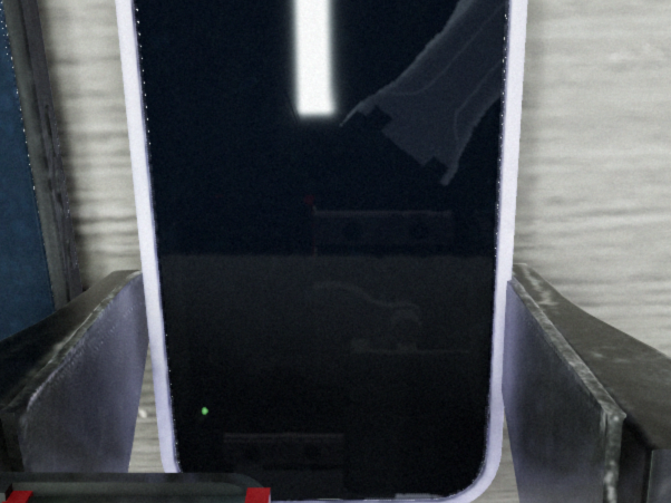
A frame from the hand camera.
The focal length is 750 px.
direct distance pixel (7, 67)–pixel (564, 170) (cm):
12.4
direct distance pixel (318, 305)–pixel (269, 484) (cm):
4.5
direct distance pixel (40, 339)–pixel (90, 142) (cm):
6.0
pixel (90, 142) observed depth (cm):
17.2
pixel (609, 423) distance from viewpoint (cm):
10.2
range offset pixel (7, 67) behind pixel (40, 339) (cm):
2.5
